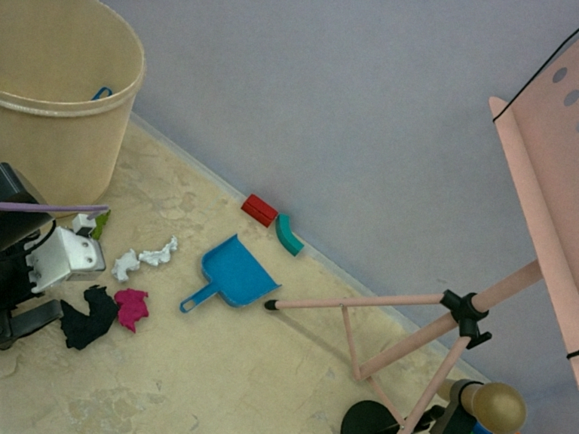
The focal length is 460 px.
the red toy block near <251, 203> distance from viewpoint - 838 millimeters
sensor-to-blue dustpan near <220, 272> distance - 754 millimeters
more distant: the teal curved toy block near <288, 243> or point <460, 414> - The teal curved toy block near <288, 243>
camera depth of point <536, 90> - 533 millimeters
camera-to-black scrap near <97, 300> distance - 635 millimeters
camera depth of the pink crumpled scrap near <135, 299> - 650 millimeters
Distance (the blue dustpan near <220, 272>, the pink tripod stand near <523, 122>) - 487 millimeters
